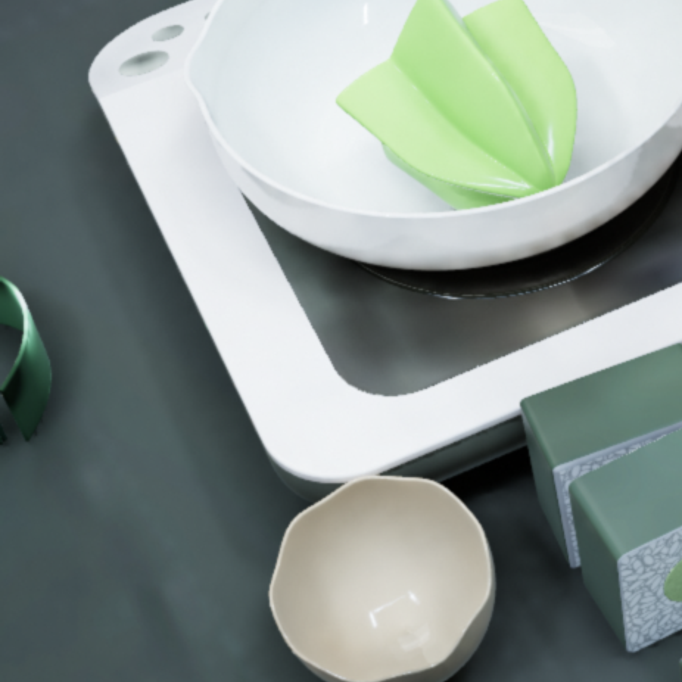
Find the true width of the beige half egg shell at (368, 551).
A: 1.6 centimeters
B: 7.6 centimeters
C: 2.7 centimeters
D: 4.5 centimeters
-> D
